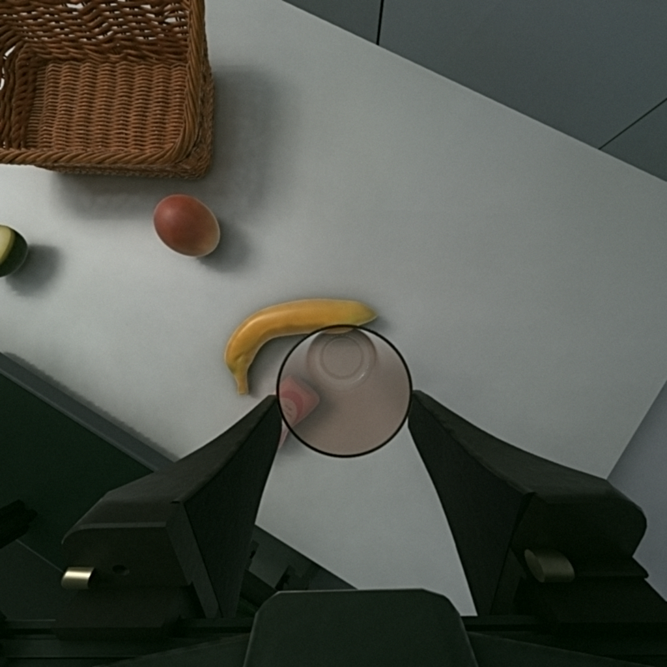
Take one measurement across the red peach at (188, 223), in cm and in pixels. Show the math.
Actual size: about 6.3 cm
Opposite edges: (166, 245), (206, 206)
Apparent size = sqrt((206 - 166)^2 + (245 - 206)^2) = 56 px
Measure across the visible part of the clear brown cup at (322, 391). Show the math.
Actual size: about 7.2 cm
Opposite edges: (275, 391), (412, 391)
Apparent size = 412 - 275 = 137 px
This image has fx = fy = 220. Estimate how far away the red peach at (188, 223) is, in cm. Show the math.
Depth = focal length * actual size / apparent size = 220 * 6.3 / 56 = 24.8 cm
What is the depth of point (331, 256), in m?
0.27
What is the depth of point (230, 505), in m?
0.07
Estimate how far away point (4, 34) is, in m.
0.26
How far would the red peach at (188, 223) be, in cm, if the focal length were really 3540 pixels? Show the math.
Depth = focal length * actual size / apparent size = 3540 * 6.3 / 56 = 398.2 cm
